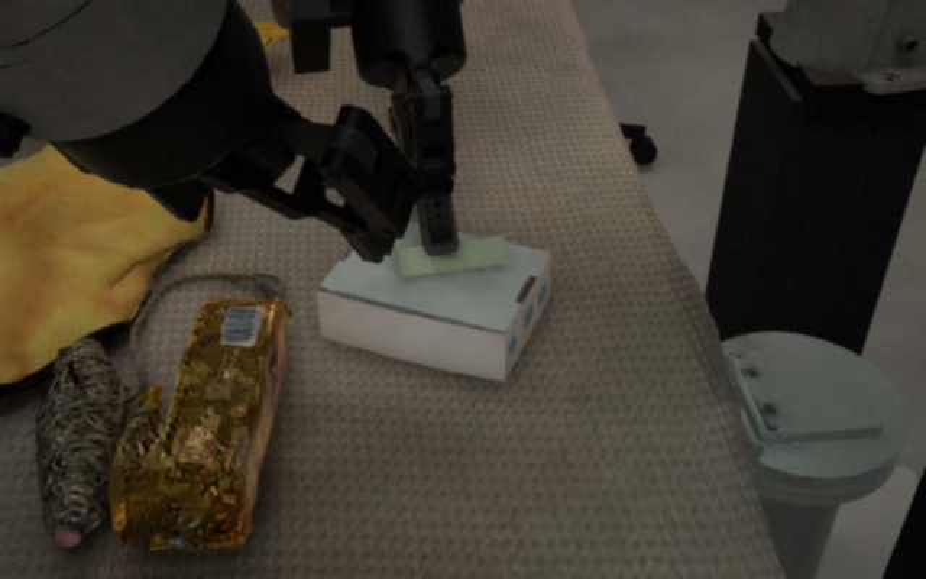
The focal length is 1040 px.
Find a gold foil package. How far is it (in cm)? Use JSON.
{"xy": [219, 392], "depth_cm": 57.7}
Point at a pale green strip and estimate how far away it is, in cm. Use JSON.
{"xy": [478, 256], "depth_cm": 68.5}
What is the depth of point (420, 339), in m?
0.658
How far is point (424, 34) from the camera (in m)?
0.667
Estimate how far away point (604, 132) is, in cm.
91.8
